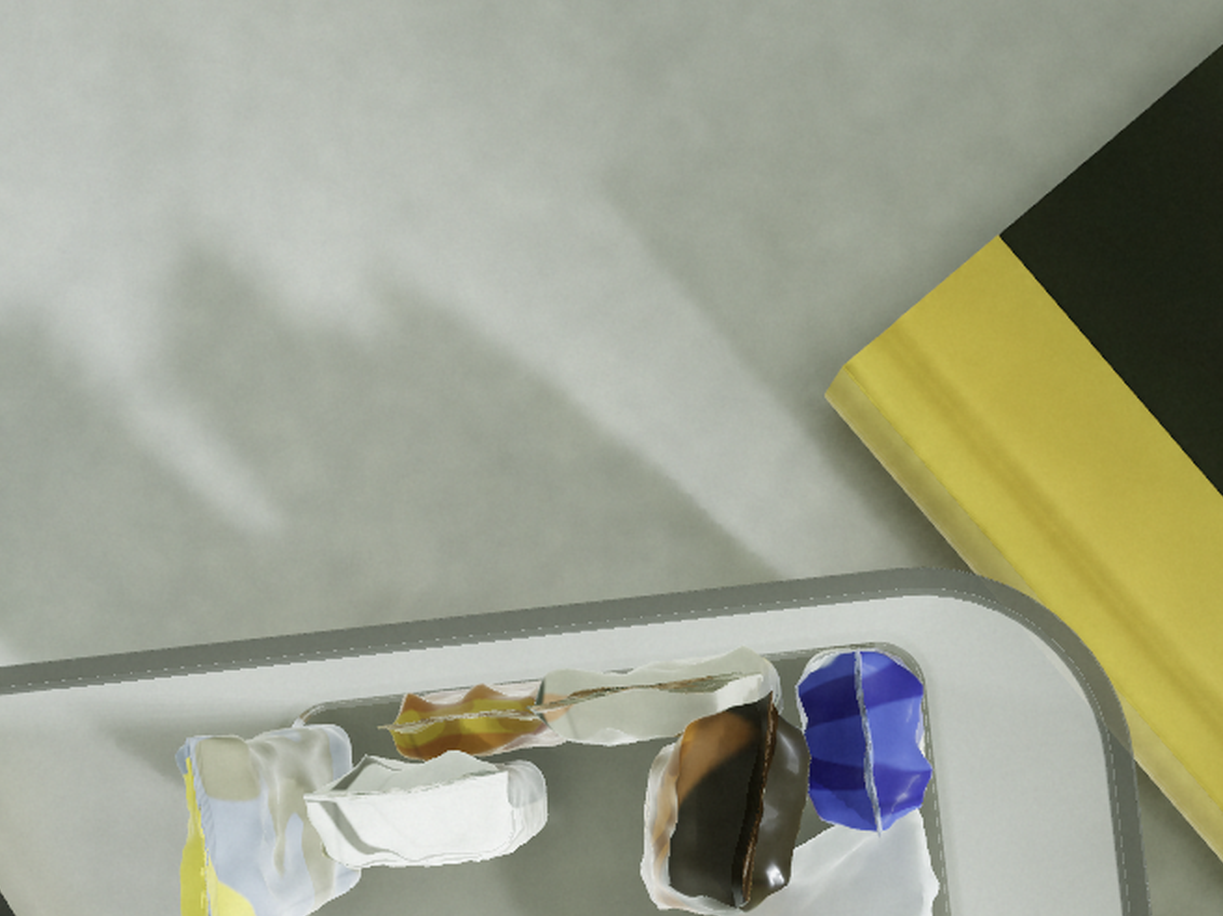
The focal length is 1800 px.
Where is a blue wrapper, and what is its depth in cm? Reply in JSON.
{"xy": [872, 792], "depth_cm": 28.0}
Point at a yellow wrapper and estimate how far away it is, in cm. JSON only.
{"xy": [283, 879], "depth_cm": 30.9}
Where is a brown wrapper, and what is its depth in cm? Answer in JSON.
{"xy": [704, 797], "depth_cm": 26.9}
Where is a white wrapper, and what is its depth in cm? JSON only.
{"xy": [440, 794], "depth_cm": 27.8}
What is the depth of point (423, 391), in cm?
36.9
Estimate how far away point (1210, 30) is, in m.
0.370
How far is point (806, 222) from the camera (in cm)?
36.9
